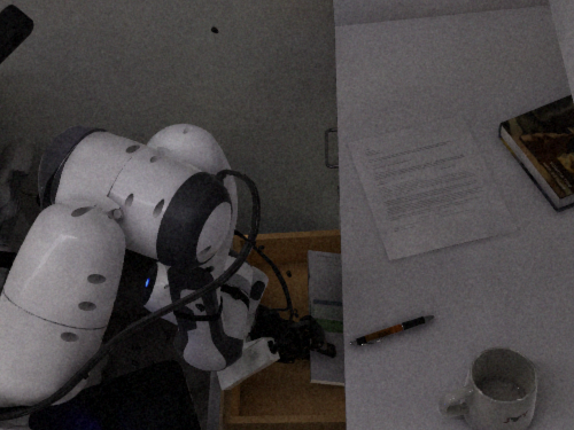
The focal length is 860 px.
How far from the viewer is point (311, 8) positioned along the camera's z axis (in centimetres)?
183.5

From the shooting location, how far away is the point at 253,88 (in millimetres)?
2012

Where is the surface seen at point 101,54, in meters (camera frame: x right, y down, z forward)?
(-0.418, -0.361, 1.927)

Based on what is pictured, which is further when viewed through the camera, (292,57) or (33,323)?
(292,57)

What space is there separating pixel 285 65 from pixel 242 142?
27.1cm

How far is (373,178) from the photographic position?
157.3 centimetres

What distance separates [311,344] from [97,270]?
2.237 feet

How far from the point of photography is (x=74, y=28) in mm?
1868

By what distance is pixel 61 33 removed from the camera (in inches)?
74.03

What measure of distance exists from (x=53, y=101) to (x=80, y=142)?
3.991 feet

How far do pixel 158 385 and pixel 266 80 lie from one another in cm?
88.3

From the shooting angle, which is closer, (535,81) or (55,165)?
(55,165)

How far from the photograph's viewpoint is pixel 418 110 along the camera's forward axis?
166.6 cm

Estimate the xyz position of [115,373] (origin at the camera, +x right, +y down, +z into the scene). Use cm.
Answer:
(-48.0, 44.3, 235.6)

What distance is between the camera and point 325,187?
2.29 m

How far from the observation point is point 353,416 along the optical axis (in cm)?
129.2
